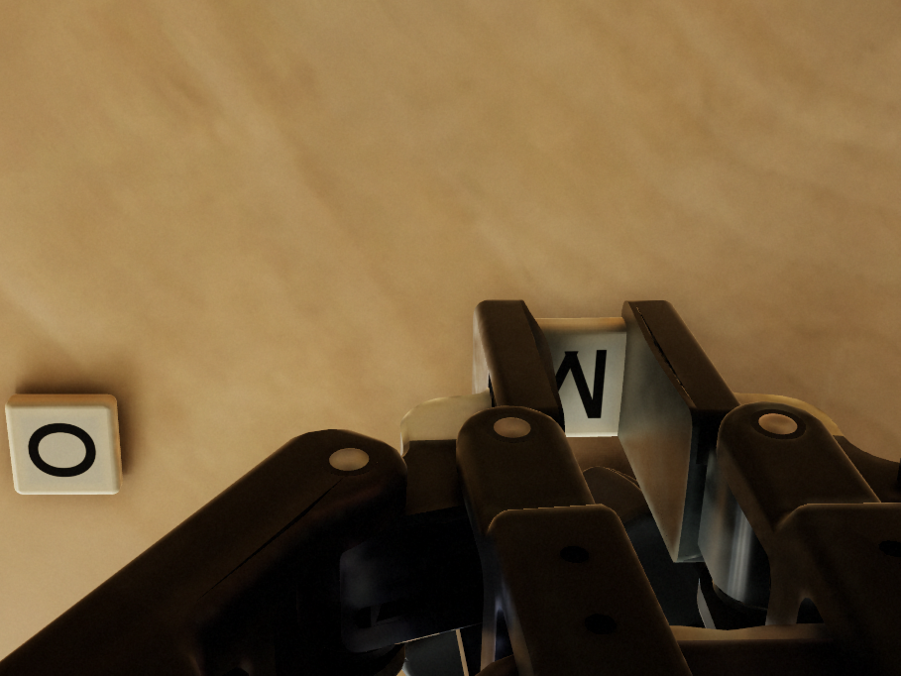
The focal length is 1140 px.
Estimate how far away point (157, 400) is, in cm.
20.2
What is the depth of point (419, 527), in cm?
11.9
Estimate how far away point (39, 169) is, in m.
0.186
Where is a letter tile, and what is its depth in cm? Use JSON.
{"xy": [53, 447], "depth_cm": 20.0}
